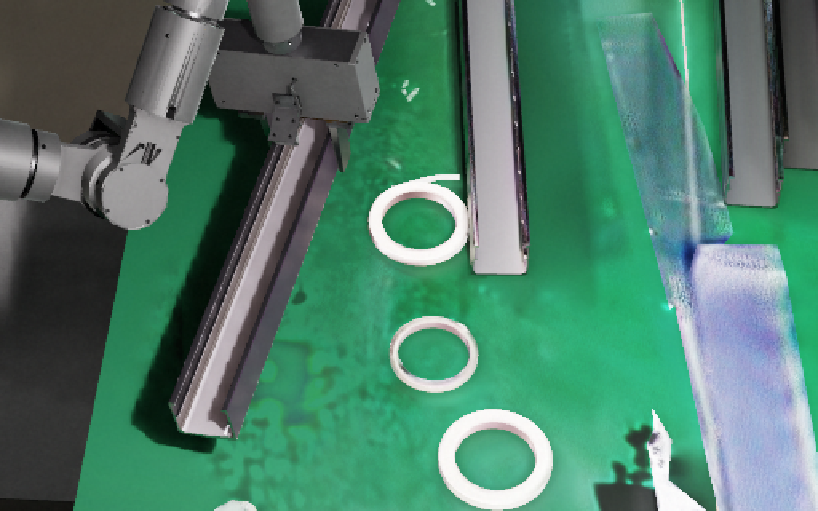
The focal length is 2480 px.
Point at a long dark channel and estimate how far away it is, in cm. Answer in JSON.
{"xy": [232, 331], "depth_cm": 235.1}
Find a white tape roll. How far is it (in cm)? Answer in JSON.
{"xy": [451, 202], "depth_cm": 255.3}
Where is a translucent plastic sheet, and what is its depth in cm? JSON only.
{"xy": [746, 433], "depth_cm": 239.5}
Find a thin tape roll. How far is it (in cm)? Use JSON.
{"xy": [457, 379], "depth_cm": 241.4}
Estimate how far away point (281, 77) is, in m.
2.356
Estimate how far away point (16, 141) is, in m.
2.265
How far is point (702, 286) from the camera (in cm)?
250.6
